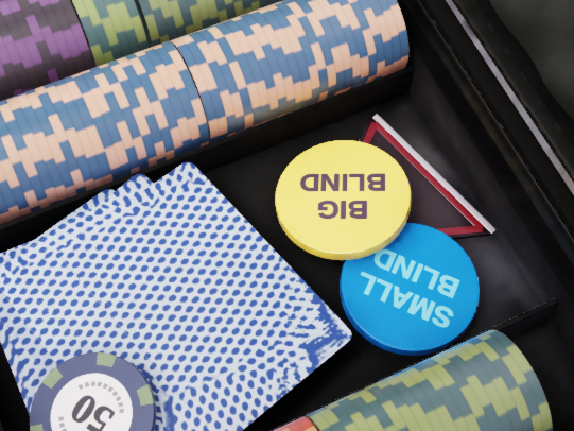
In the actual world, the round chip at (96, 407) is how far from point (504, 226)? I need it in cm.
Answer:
The distance is about 15.5 centimeters.
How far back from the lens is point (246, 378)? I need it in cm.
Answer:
33.8 centimeters or so.
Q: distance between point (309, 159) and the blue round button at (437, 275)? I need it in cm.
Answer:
Just about 6.4 centimeters.
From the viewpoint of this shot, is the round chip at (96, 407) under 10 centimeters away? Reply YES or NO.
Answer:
NO
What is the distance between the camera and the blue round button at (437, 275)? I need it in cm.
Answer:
37.0 centimeters, roughly.
